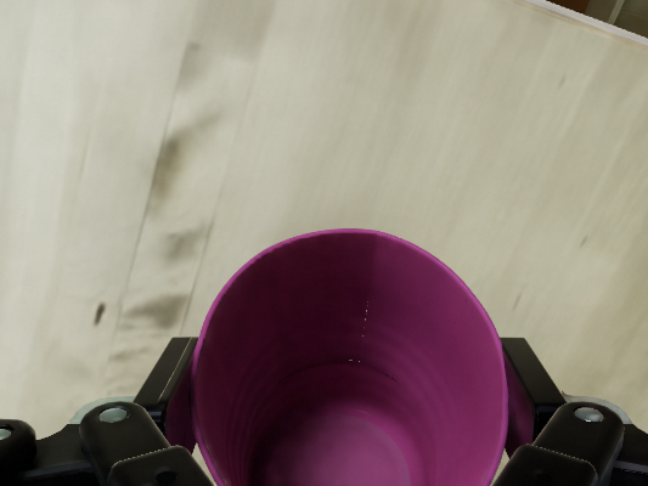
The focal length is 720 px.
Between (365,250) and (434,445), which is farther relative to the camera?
(434,445)

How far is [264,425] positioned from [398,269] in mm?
74

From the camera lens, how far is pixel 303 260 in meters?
0.19

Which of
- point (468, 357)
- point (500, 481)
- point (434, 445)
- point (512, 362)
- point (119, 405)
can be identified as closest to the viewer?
point (500, 481)

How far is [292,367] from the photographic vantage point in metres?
0.22

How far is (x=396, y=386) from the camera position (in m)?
0.22

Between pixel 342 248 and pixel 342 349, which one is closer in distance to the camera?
pixel 342 248

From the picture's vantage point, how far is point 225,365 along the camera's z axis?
0.596 feet

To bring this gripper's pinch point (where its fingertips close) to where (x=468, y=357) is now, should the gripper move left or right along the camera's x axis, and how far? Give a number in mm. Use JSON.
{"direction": "right", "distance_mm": 30}

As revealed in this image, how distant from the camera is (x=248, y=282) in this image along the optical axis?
0.18 meters

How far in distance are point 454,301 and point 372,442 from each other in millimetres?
76

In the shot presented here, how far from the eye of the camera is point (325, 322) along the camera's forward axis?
0.691 ft

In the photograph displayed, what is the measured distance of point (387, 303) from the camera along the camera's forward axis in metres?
0.20

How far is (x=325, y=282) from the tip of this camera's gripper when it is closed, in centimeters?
2.5

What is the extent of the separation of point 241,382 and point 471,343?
6.4 centimetres

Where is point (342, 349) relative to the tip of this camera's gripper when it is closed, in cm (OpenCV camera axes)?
(-0.1, 0.4, 4.0)

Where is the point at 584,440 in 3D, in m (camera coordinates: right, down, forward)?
(0.043, 0.033, 0.117)

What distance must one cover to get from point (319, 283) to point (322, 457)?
0.07 m

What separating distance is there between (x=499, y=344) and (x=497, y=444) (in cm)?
2.3

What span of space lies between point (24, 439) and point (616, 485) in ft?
0.33

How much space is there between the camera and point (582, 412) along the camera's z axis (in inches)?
4.98

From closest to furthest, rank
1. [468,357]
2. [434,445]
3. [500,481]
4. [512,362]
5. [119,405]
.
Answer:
[500,481] → [119,405] → [512,362] → [468,357] → [434,445]

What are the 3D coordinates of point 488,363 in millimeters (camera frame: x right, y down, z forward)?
(39, 29, 169)

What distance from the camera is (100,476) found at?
0.11m

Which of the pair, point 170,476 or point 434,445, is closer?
point 170,476

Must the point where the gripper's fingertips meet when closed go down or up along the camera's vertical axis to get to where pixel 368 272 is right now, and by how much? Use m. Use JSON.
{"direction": "up", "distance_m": 0.021}

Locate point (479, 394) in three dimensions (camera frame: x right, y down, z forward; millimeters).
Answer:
(38, 37, 174)
